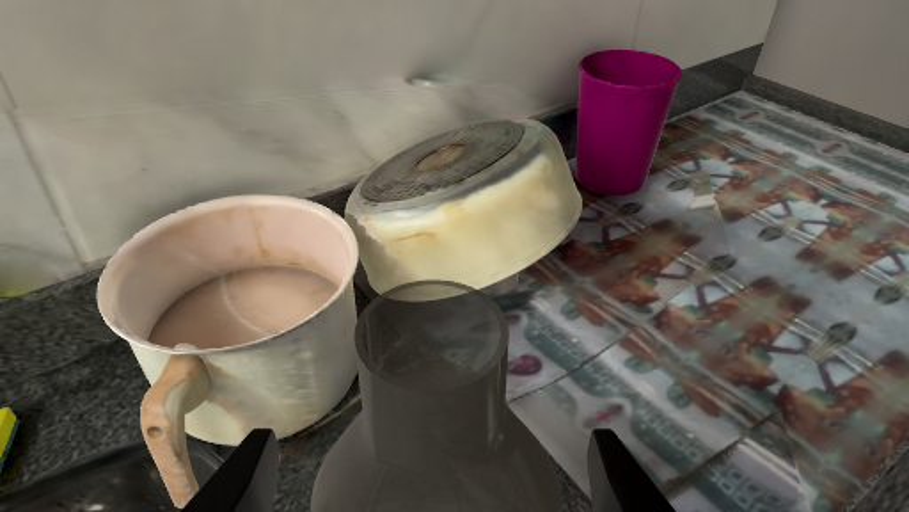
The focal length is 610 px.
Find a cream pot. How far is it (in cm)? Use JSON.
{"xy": [235, 331], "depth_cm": 45.5}
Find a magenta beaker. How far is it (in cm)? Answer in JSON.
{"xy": [615, 159], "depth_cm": 64.8}
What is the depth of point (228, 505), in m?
0.107
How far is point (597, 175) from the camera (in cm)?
67.0
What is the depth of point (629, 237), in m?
0.623
